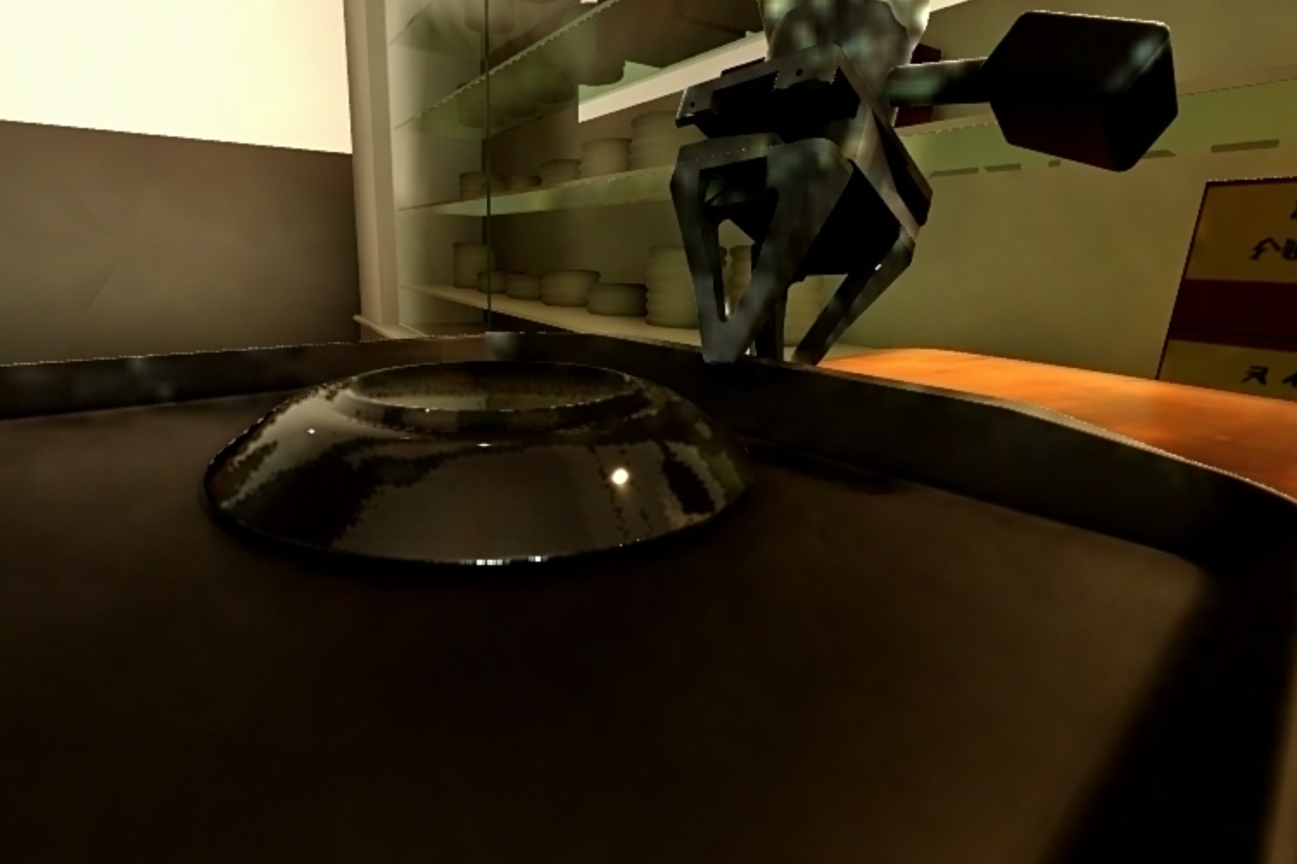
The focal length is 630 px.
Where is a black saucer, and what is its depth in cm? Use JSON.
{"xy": [570, 462], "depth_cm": 13.6}
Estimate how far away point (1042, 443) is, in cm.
16.1
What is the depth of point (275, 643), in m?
0.10
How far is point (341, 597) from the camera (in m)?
0.11
